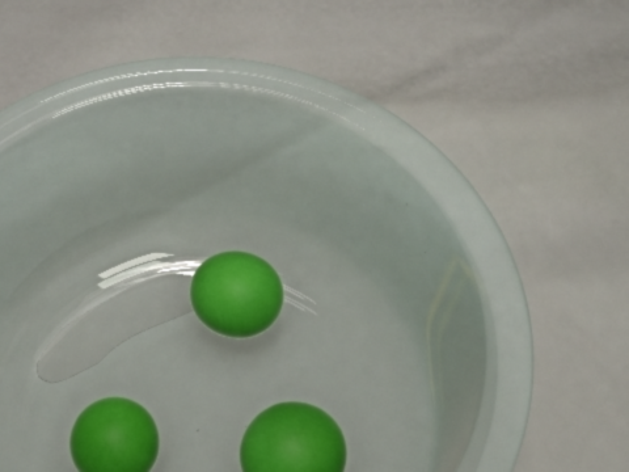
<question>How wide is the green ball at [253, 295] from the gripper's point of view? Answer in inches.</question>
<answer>around 0.7 inches</answer>
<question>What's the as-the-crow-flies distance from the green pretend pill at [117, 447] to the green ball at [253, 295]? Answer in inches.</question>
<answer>around 1.4 inches</answer>
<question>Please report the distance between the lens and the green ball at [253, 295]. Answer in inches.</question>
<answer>around 9.9 inches</answer>
